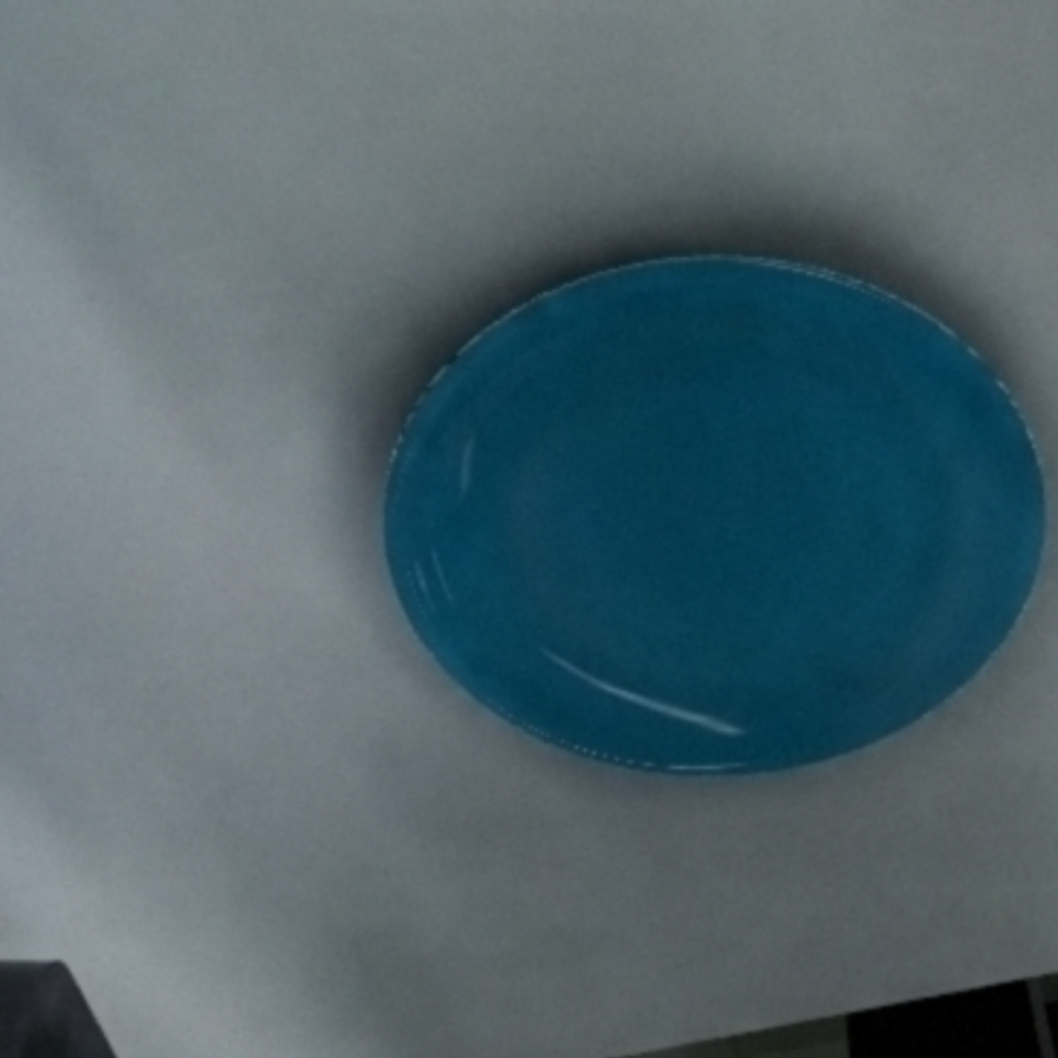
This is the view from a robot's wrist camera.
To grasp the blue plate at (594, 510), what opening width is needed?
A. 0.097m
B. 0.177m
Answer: A. 0.097m
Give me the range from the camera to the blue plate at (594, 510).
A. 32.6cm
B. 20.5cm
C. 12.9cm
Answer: B. 20.5cm
